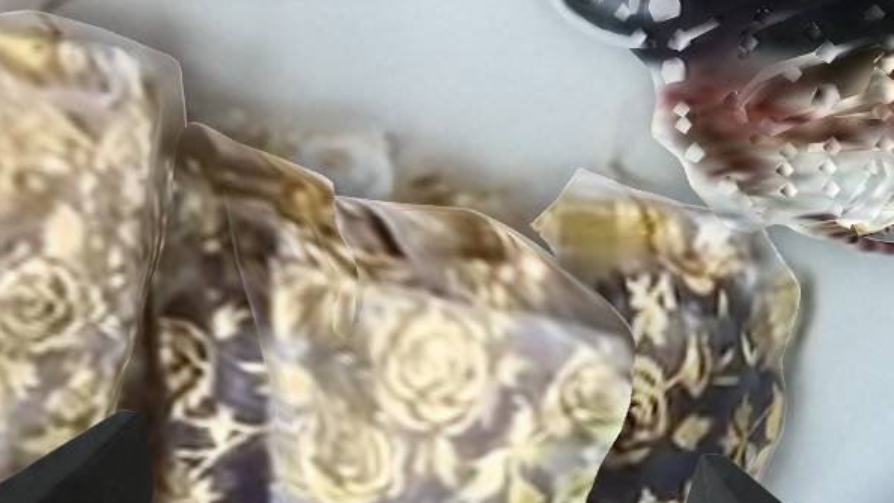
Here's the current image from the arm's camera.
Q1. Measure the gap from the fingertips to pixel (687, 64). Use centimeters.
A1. The fingertips are 10.5 cm from pixel (687, 64).

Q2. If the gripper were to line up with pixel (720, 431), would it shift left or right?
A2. My answer: right.

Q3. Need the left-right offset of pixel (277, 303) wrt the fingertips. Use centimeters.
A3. 3.2 cm left, more or less.

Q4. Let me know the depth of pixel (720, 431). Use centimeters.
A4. It's 18.7 cm away.

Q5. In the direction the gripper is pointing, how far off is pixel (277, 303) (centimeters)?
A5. Pixel (277, 303): 6.4 cm.

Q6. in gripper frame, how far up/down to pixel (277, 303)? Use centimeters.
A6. You'd move 1.9 cm down.

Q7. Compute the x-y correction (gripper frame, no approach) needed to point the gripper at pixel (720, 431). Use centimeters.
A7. Go 6.2 cm right and 4.8 cm down.

